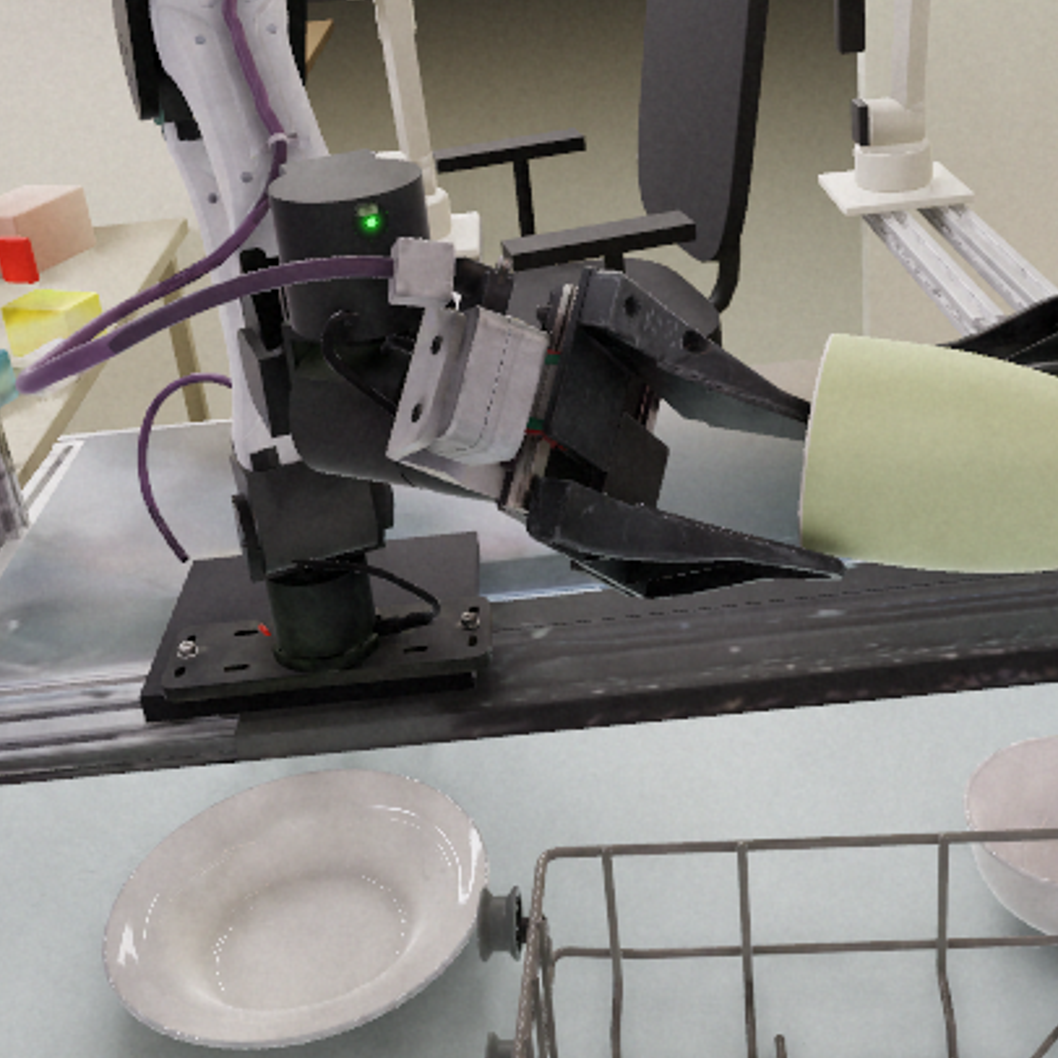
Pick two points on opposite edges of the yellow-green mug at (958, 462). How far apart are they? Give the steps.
Real size ≈ 7.7 cm
Edges: (944, 570), (974, 354)
Apparent size = √((974 − 944)² + (570 − 354)²) = 218 px
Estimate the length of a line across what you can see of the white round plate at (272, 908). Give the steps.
Real size ≈ 18.1 cm
Edges: (104, 973), (484, 847)
Apparent size = √((484 − 104)² + (973 − 847)²) = 400 px
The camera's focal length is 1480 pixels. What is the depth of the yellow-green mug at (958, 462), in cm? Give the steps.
Distance = focal length × real size ÷ apparent size = 1480 × 7.7 ÷ 218 = 52.3 cm
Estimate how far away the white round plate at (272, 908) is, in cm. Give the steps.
Distance = focal length × real size ÷ apparent size = 1480 × 18.1 ÷ 400 = 67.0 cm
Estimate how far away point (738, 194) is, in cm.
213.9
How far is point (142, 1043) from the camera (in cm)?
67.6
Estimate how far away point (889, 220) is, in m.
1.570
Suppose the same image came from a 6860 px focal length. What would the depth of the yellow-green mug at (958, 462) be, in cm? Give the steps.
Distance = focal length × real size ÷ apparent size = 6860 × 7.7 ÷ 218 = 242.3 cm
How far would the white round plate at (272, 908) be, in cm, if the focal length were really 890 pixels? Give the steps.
Distance = focal length × real size ÷ apparent size = 890 × 18.1 ÷ 400 = 40.3 cm
